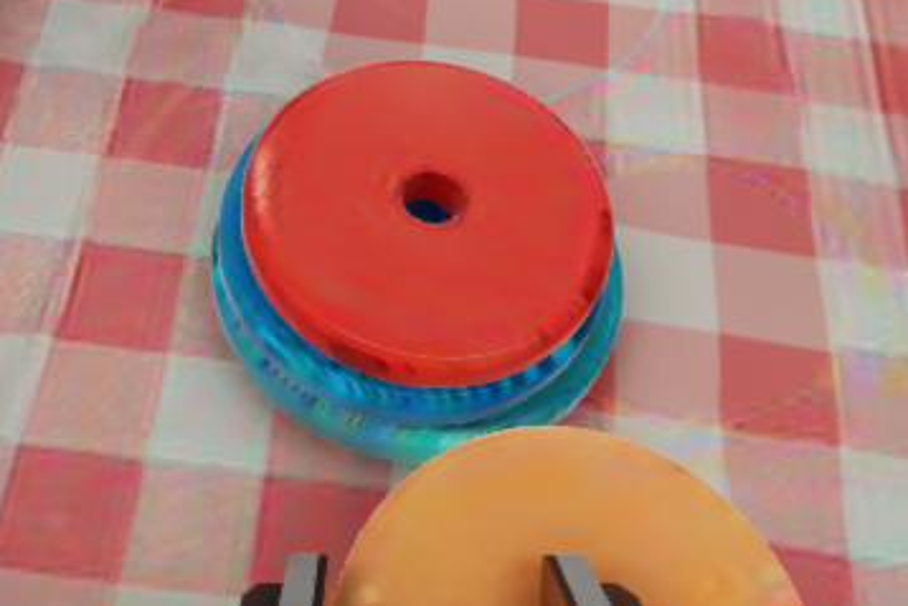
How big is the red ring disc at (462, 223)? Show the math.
Actual size ~ 9.7 cm
Edges: (241, 223), (613, 223)
Apparent size = 613 - 241 = 372 px
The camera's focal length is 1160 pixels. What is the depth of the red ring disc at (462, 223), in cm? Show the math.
Distance = focal length * actual size / apparent size = 1160 * 9.7 / 372 = 30.2 cm
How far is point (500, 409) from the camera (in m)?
0.297
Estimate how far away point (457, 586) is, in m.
0.203
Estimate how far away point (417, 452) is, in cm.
29.8
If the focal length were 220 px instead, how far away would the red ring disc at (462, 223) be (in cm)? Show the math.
Distance = focal length * actual size / apparent size = 220 * 9.7 / 372 = 5.7 cm
